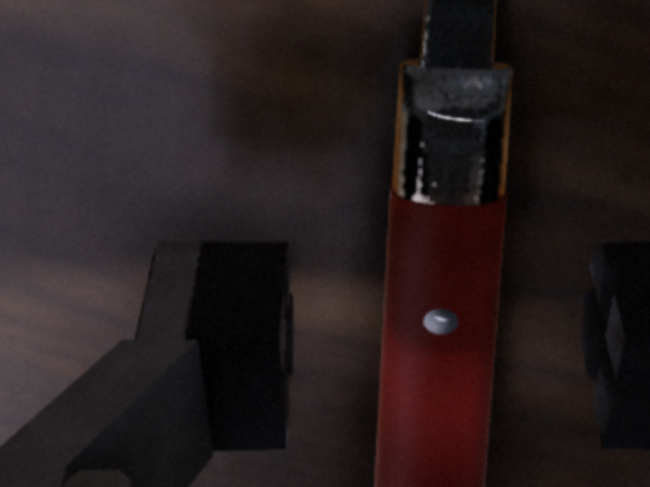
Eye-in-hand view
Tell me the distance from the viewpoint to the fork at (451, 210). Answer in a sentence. Looking through the camera, the fork at (451, 210) is about 13.1 centimeters away.
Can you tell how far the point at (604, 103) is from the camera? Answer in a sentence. From where the picture was taken, the point at (604, 103) is about 13.1 centimeters away.
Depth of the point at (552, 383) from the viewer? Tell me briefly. The depth of the point at (552, 383) is 16.3 centimeters.
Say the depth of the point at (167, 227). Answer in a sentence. By my estimate, the point at (167, 227) is 14.6 centimeters from the camera.
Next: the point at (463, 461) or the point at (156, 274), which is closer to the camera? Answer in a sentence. Measured from the camera, the closer of the point at (463, 461) and the point at (156, 274) is the point at (156, 274).
